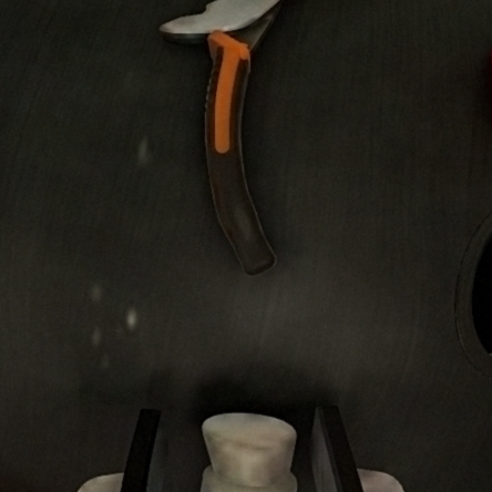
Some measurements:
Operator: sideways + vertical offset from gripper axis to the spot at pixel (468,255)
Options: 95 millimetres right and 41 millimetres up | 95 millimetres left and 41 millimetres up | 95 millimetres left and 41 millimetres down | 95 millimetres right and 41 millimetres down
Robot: 95 millimetres right and 41 millimetres up
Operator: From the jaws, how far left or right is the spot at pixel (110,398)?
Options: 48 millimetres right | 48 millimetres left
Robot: 48 millimetres left
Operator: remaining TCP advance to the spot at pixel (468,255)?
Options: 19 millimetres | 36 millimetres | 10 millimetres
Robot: 36 millimetres
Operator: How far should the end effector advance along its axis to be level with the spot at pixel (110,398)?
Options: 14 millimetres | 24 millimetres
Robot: 14 millimetres
